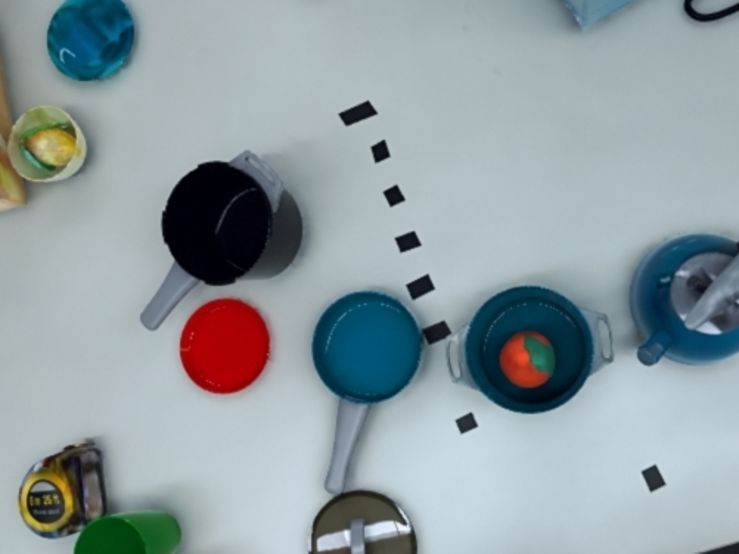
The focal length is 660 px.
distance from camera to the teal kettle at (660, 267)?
~559 mm.
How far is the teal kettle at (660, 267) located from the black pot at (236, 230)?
~434 mm.
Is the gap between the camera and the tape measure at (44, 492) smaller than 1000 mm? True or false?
True.
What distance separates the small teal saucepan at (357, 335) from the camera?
~686 mm.
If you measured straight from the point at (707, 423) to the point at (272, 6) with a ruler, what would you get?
~629 mm.
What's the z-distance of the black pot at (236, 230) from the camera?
~734 mm.
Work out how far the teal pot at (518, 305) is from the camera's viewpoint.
~643 mm.
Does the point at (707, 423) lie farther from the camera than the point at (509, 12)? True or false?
False.
